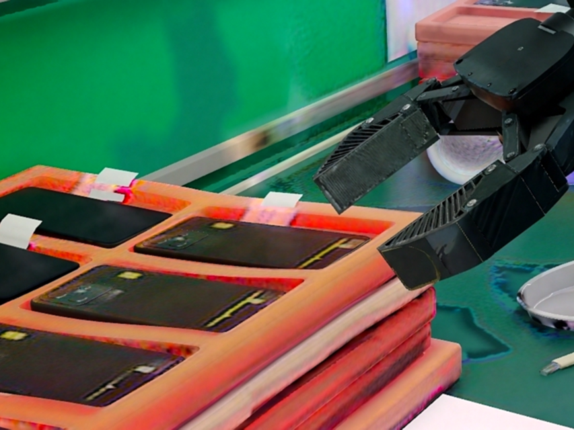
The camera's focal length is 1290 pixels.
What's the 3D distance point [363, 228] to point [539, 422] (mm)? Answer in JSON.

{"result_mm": 177}

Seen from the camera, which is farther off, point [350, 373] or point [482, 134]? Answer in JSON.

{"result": "point [350, 373]"}

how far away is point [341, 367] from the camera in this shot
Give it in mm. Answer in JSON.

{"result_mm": 809}

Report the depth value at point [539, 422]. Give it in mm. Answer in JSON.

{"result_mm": 864}

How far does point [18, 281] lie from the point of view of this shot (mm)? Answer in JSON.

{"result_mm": 872}

